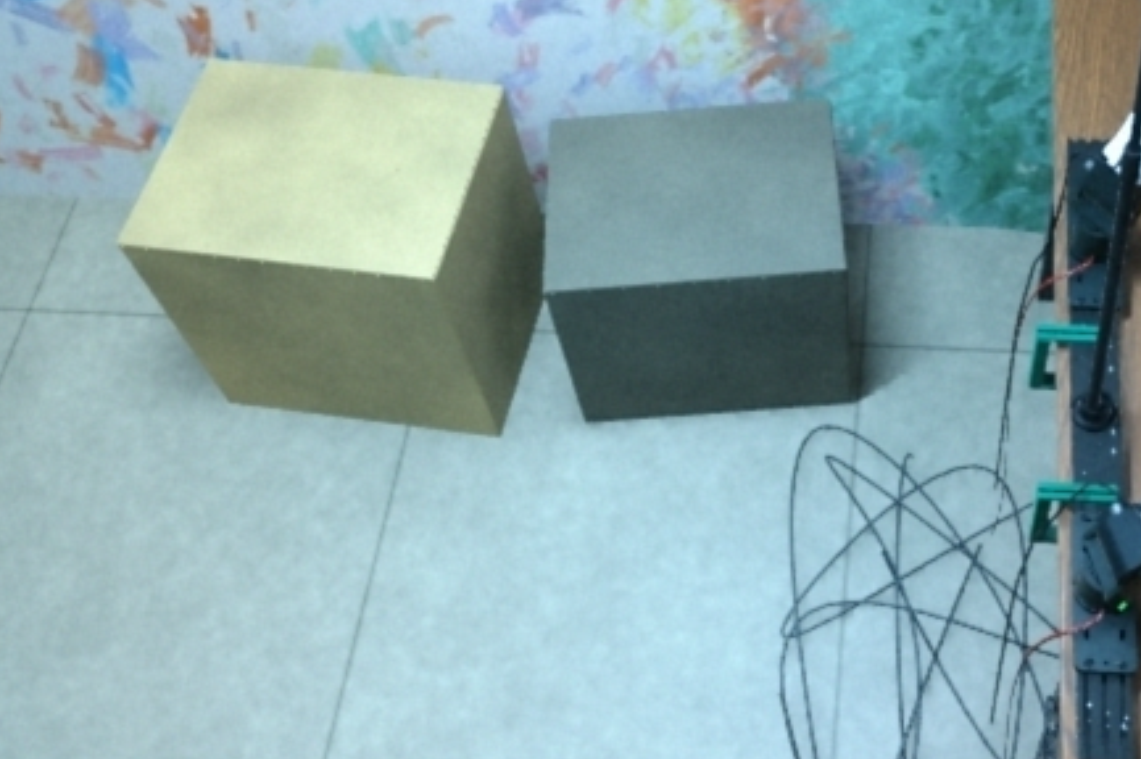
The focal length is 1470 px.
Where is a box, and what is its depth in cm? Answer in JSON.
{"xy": [694, 262], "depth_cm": 242.0}
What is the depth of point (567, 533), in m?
2.649
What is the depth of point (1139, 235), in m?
1.999
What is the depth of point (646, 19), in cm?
255.3
